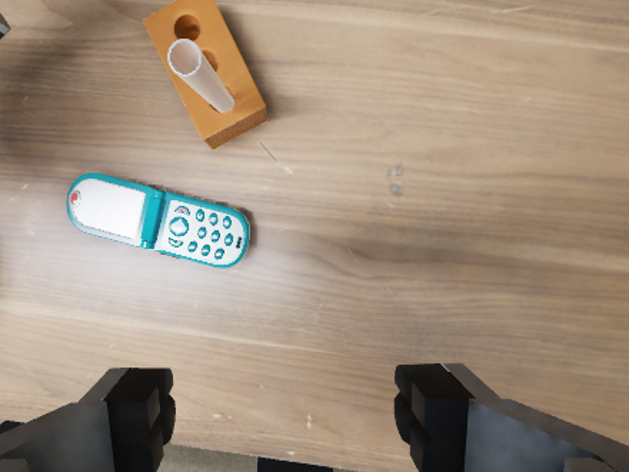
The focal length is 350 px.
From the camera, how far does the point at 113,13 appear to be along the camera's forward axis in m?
0.285

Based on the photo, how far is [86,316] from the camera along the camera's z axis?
0.293 meters

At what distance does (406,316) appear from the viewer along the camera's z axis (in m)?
0.326

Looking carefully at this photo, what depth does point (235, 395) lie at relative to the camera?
0.312m

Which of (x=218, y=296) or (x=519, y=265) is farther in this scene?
(x=519, y=265)

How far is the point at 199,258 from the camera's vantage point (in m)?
0.285

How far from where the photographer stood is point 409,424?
83 millimetres

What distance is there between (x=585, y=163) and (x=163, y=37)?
0.353 meters

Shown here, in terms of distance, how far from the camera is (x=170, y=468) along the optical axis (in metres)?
1.170

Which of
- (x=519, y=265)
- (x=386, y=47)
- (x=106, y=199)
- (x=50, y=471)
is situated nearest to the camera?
(x=50, y=471)

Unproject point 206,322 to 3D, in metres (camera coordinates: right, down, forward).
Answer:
(-0.100, 0.079, 0.306)

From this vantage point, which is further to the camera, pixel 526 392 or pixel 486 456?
pixel 526 392

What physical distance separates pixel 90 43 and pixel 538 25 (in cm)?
37.0

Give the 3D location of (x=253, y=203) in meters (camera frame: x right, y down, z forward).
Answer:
(-0.056, -0.027, 0.306)

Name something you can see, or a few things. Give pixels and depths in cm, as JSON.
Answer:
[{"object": "teal flip phone", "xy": [190, 219], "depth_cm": 28.2}, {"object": "clear test tube", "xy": [190, 57], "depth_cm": 17.1}]

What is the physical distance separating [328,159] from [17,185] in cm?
27.7

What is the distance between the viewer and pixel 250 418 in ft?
1.031

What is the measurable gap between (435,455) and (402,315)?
0.846 feet
